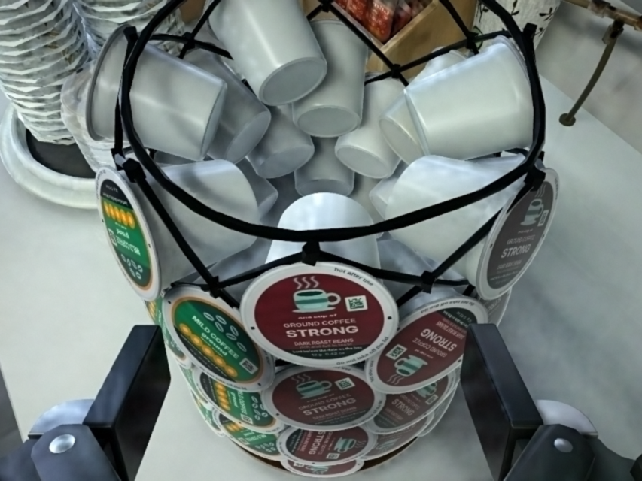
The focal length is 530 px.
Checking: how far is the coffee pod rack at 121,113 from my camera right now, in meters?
0.174 m
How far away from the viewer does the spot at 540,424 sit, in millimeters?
112 mm
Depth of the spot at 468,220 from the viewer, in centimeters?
17.3 cm
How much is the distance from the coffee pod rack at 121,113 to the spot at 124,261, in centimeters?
5.4 cm
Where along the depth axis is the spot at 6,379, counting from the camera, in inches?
15.7 in
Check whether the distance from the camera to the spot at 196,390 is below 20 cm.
no
